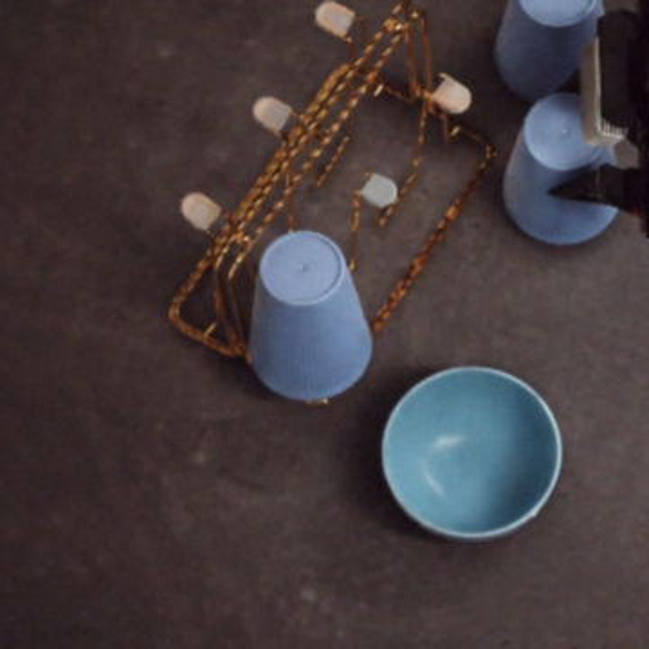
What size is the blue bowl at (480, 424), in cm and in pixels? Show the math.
True span ≈ 11.9 cm
Edges: (382, 453), (560, 453)
Span in pixels = 560 − 382 = 178 px
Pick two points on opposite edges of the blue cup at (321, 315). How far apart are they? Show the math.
True span ≈ 7.5 cm
Edges: (252, 315), (363, 315)
Span in pixels = 363 − 252 = 111 px
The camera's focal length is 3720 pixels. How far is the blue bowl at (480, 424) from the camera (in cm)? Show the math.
Depth = focal length × true span / span in pixels = 3720 × 11.9 / 178 = 248.7 cm
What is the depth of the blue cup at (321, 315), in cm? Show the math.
Depth = focal length × true span / span in pixels = 3720 × 7.5 / 111 = 251.4 cm
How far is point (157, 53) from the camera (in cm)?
264.2
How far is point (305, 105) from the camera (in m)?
2.63
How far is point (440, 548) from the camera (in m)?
2.53
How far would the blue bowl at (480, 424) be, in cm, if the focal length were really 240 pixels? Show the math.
Depth = focal length × true span / span in pixels = 240 × 11.9 / 178 = 16.0 cm
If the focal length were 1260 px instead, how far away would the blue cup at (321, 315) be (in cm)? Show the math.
Depth = focal length × true span / span in pixels = 1260 × 7.5 / 111 = 85.1 cm
